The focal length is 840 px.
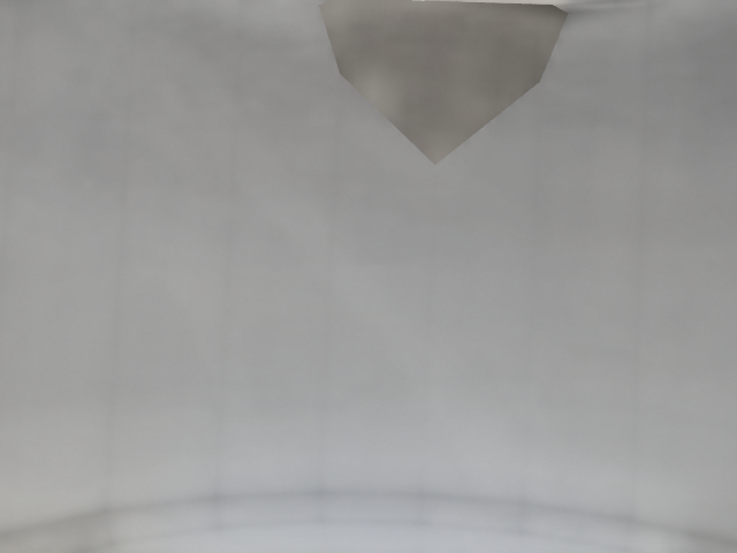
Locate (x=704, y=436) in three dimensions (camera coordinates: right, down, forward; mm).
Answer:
(48, 23, 120)

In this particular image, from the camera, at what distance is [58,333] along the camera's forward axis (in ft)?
0.370

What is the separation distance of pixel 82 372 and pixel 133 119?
3.6 centimetres

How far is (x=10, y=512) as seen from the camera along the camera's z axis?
0.109m

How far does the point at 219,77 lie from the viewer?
12.8 centimetres

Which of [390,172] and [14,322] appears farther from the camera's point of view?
[390,172]

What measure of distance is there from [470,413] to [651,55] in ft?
0.204

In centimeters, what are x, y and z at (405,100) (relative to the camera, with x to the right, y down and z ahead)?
(0.6, -2.8, 13.5)

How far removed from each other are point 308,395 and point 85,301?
0.038 metres

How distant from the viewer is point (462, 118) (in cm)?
13.5

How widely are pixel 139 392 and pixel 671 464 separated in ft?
0.259

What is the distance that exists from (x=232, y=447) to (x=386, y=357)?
0.028 metres

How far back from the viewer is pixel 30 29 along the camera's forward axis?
10.7 centimetres

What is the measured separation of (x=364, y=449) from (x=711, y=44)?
0.266ft

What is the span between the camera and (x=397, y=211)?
0.136 meters

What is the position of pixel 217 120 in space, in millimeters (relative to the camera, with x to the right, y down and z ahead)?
(-23, -24, 128)

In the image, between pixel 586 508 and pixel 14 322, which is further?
pixel 586 508

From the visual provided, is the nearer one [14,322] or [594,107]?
[14,322]

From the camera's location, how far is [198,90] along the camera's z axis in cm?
12.6

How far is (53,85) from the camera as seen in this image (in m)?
0.110

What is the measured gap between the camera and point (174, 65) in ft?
0.405
